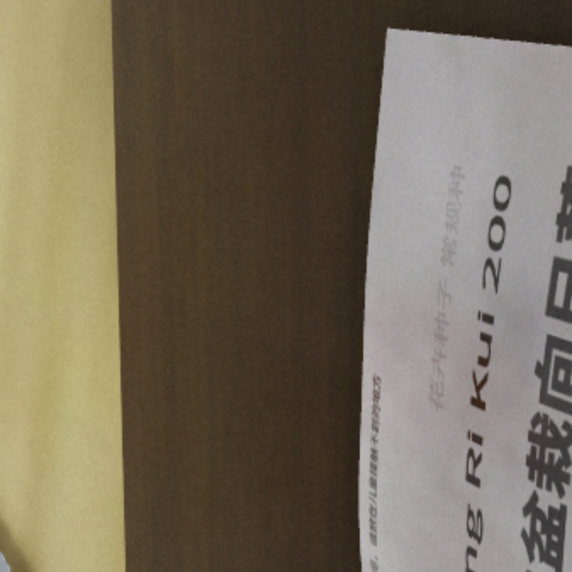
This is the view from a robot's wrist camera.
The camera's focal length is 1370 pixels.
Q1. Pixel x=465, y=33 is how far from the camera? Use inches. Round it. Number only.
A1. 6

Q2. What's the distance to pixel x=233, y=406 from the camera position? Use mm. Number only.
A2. 189

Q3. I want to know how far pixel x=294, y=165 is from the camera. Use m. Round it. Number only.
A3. 0.17

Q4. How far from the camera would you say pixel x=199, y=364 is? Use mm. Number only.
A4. 195

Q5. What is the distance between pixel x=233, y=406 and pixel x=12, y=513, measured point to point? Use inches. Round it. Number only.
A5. 5

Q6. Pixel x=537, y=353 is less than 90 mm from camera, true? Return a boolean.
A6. false

